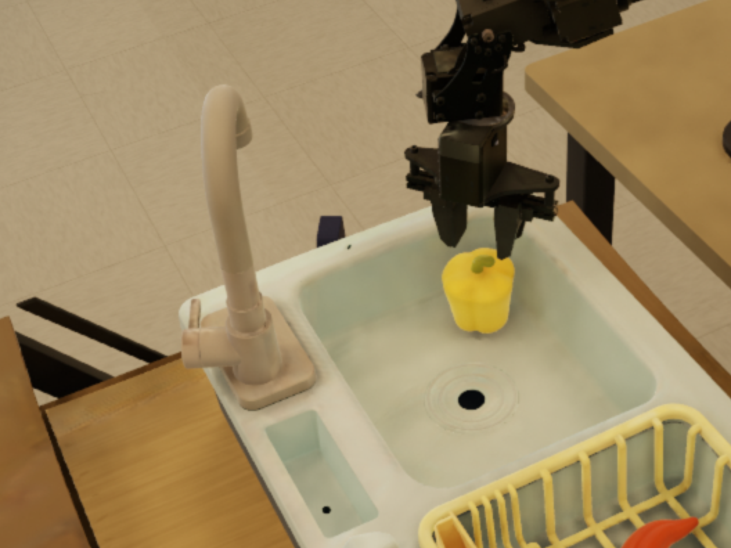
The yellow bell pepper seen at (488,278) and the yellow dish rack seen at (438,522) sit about 8.4 inches from each other.
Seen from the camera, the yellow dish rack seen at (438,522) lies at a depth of 28.7 inches.
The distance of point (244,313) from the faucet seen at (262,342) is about 1.0 inches.
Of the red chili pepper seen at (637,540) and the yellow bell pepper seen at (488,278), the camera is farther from the yellow bell pepper.
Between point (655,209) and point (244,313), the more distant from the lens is point (655,209).
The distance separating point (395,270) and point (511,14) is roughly 9.4 inches.
